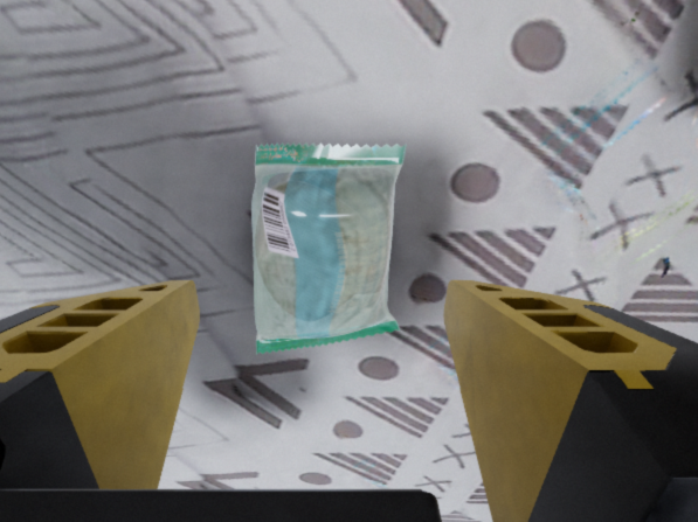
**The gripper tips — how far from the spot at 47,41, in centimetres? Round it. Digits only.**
11

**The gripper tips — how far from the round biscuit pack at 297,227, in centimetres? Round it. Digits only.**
2

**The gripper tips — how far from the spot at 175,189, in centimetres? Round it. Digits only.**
7

